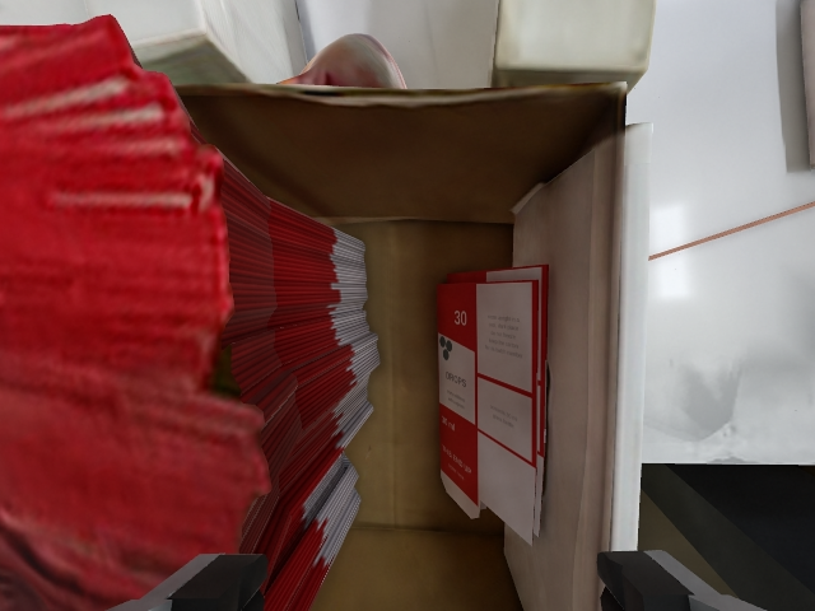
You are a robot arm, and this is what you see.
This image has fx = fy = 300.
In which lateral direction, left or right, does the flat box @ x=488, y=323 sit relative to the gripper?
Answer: Right, no doubt.
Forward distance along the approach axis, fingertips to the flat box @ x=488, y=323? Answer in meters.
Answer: 0.115 m or so.
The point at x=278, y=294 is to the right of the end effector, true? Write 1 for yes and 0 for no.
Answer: 0
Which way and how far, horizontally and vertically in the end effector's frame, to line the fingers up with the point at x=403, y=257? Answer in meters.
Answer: Aligning the claw with the point at x=403, y=257 in the gripper's own frame takes 0.029 m left and 0.146 m up.
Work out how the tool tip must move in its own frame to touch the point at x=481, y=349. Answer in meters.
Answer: The TCP reaches the point at x=481, y=349 after a tool-frame translation of 0.032 m right, 0.065 m up and 0.126 m forward.
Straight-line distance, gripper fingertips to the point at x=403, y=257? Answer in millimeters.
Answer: My estimate: 220 mm.
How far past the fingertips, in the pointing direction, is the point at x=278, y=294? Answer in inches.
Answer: About 1.9 in, forward only.
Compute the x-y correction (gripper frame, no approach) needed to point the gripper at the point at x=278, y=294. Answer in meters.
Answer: To center the point at x=278, y=294 on the tool axis, the gripper moves 0.072 m left and 0.084 m up.
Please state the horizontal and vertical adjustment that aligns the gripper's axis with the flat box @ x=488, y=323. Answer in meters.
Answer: Move the gripper 0.035 m right and 0.081 m up.
